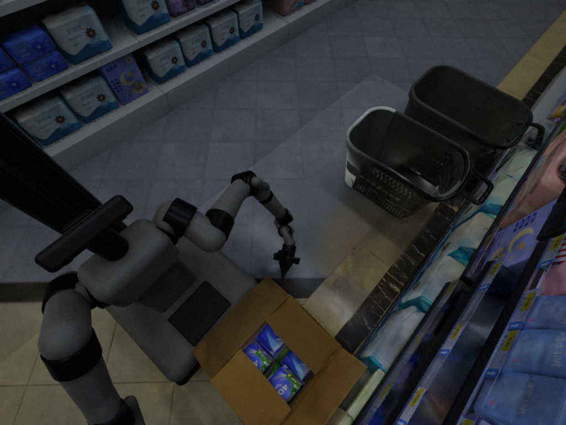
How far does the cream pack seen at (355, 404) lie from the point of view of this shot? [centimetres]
80
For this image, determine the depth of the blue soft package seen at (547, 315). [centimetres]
46
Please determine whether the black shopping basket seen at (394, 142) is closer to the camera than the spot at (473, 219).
No.
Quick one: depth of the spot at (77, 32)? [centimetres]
131
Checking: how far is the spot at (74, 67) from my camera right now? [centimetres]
140
